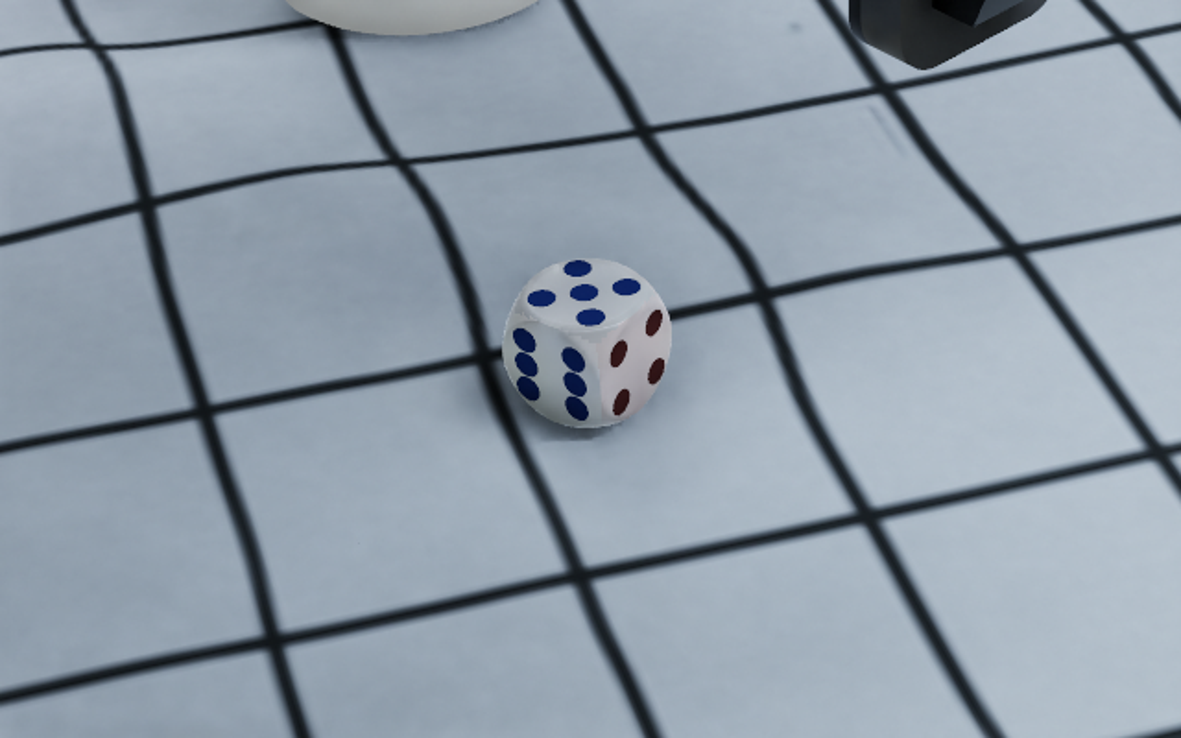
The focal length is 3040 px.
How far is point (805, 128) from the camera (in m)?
0.44
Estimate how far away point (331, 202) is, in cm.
42.7
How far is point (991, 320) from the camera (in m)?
0.40
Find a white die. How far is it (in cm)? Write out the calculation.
Position in the image: (587, 312)
Edge pixels: (570, 425), (603, 260)
Size in pixels = √((603 − 570)² + (425 − 260)²) = 168 px
True size ≈ 2.2 cm
Depth = focal length × true size ÷ size in pixels = 3040 × 2.2 ÷ 168 = 39.8 cm
